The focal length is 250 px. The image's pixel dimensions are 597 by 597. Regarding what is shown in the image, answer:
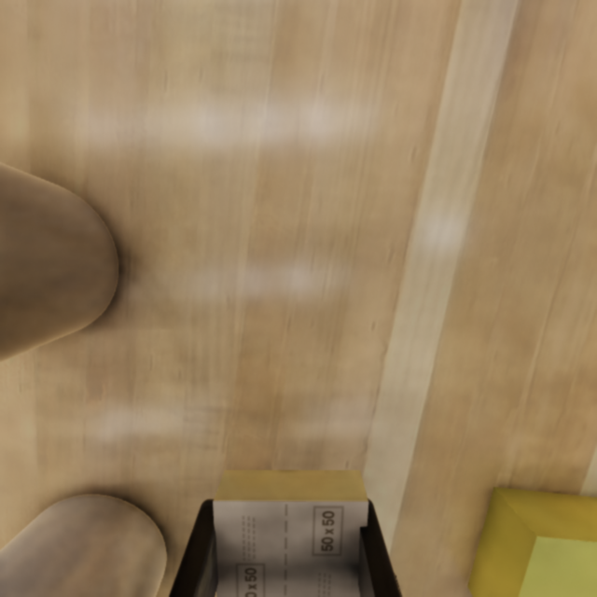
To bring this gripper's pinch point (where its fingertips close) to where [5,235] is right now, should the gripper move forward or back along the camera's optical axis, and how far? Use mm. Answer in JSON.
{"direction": "back", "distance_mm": 24}

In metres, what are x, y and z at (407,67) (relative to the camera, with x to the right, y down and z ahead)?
(0.049, -0.104, 0.111)

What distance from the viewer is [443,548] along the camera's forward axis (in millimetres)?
152

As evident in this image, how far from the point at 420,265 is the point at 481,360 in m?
0.06

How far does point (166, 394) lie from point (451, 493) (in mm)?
174

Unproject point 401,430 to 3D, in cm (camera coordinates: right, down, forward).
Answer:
(5.8, 7.4, 13.9)

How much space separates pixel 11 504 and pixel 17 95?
0.21 metres

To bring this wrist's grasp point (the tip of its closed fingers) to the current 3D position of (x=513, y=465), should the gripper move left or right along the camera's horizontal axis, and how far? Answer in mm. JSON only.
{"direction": "right", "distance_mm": 128}

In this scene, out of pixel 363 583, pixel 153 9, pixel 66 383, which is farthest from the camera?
pixel 66 383

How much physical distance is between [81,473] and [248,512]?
127 mm

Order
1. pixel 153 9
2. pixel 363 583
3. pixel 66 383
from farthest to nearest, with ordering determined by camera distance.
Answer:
1. pixel 66 383
2. pixel 153 9
3. pixel 363 583

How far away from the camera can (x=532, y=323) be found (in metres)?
0.13

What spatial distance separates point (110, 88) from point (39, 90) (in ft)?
0.10

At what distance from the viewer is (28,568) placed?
104 mm

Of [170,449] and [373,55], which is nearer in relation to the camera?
[373,55]

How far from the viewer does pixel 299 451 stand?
14.0cm

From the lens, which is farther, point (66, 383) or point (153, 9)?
point (66, 383)

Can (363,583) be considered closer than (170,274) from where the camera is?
Yes

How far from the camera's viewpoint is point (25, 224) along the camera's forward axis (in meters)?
0.08

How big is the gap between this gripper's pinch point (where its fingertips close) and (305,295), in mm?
87

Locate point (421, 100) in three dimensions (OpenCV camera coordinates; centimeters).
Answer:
(5.6, -9.1, 11.4)

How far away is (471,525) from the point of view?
15.0cm

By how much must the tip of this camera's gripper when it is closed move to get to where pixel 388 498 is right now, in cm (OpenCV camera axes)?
(5.7, 3.9, 5.2)

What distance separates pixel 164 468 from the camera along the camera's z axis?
0.14m

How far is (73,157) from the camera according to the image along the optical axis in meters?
0.12

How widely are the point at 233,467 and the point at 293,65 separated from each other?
0.20m

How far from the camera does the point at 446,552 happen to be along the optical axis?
0.15m
